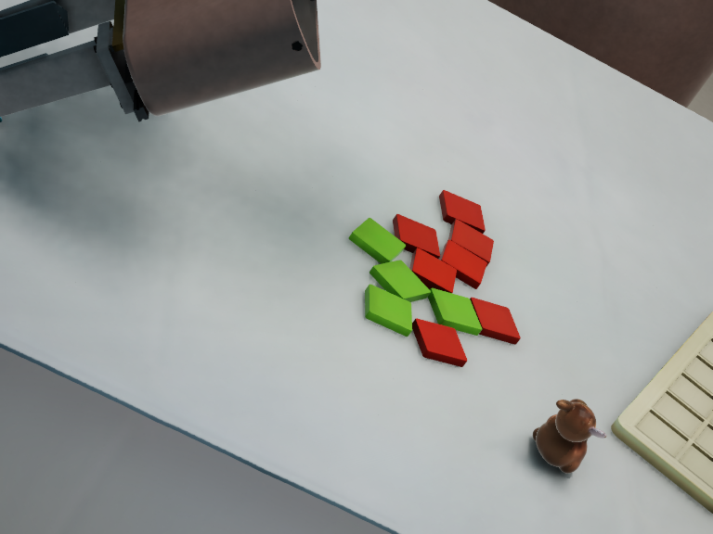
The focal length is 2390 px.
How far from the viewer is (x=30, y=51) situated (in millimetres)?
1262

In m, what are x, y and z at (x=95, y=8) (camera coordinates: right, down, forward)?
(-0.131, -0.130, 1.198)

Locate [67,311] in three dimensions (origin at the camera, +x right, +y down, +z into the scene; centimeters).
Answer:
(-13.4, 2.0, 110.4)

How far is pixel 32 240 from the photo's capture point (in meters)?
1.133

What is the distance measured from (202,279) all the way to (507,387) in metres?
0.180

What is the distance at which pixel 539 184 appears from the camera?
1450 mm

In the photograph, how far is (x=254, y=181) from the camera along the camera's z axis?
128.0 centimetres

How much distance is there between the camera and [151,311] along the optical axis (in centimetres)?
113.9

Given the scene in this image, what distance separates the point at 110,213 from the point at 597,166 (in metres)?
0.428

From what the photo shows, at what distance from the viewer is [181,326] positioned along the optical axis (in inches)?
44.96

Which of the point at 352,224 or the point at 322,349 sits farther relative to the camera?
the point at 352,224

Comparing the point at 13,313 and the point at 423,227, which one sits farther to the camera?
the point at 423,227

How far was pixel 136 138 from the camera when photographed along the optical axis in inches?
49.24

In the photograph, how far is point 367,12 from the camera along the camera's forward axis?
1508 mm

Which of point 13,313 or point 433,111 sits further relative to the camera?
point 433,111

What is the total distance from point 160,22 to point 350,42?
365mm

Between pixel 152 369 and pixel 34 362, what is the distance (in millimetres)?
63
